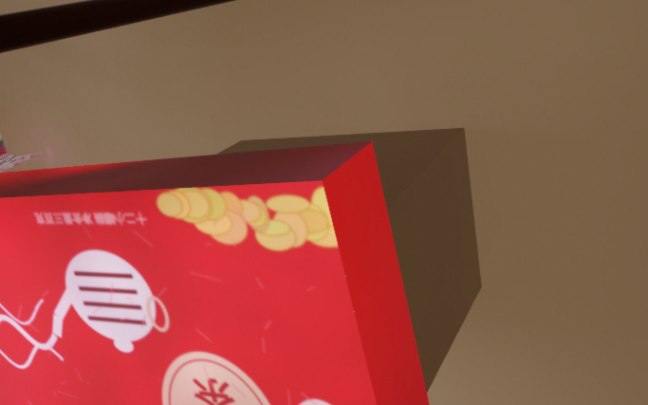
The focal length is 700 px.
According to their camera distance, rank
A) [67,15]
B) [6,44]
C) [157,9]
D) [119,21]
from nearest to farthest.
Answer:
[6,44], [67,15], [119,21], [157,9]

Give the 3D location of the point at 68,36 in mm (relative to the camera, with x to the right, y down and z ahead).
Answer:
(-217, -141, 600)

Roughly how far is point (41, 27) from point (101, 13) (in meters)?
0.071

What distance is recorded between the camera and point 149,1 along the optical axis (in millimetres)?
678

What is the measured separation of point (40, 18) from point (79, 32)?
0.151ft

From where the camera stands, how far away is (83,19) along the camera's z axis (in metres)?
0.602

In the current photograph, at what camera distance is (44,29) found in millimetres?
566

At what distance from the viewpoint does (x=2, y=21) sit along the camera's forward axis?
536 mm

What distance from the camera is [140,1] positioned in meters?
0.668

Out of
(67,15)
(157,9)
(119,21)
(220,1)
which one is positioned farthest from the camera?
(220,1)

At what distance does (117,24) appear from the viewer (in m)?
0.647

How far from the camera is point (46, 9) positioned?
57.6 cm

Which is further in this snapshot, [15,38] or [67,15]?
[67,15]

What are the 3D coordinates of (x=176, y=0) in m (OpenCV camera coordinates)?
(-0.149, -0.204, 0.714)

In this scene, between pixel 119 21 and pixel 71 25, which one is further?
pixel 119 21

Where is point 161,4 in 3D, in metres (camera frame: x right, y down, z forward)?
(-0.159, -0.195, 0.693)

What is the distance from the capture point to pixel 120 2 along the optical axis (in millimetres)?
645

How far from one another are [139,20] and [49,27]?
0.121 meters

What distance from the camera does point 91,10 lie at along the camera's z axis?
0.612m

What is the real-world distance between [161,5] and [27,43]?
16.9cm

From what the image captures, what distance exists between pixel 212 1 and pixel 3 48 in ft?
0.937

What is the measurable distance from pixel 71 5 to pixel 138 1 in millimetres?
79
